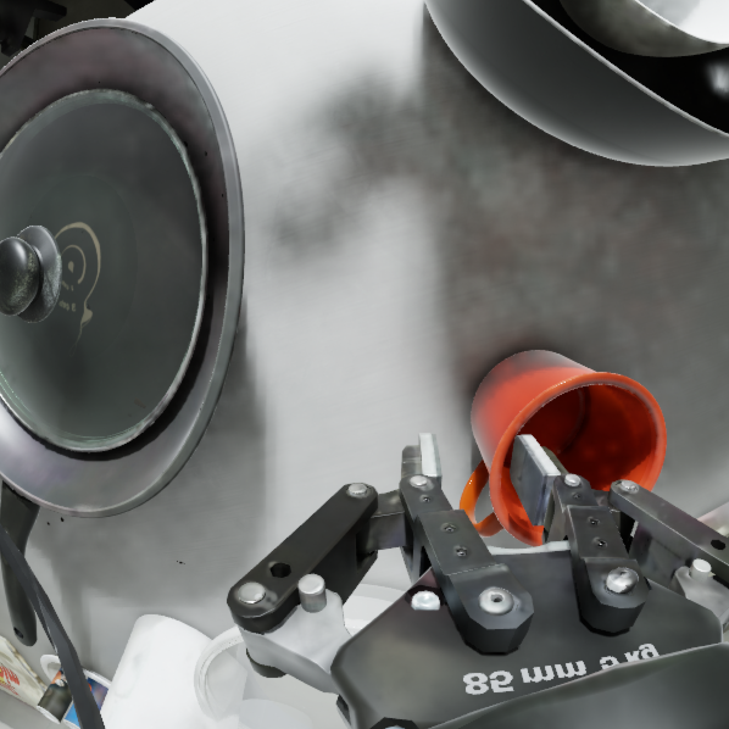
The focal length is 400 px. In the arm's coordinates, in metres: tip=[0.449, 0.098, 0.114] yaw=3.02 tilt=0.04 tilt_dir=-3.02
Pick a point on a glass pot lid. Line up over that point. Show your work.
Glass pot lid: pixel (90, 305)
Where the gripper would land: (448, 397)
Error right in the image: about -0.208 m
Error up in the image: about 0.059 m
Image right, in the arm's axes = (cos(yaw), sin(yaw)) = (cos(3.02), sin(3.02)) = (-0.993, 0.121)
Image up, in the arm's axes = (-sin(yaw), cos(yaw)) = (-0.121, -0.993)
Move = error right * image right + error up * image up = -0.208 * (-0.993, 0.121) + 0.059 * (-0.121, -0.993) = (0.199, -0.084) m
New position = tip + move = (0.449, 0.098) + (0.199, -0.084) = (0.648, 0.014) m
Distance to move = sqrt(0.199^2 + (-0.084)^2) = 0.216 m
Lined up before the move (within 0.02 m)? 0.216 >= 0.02, so no
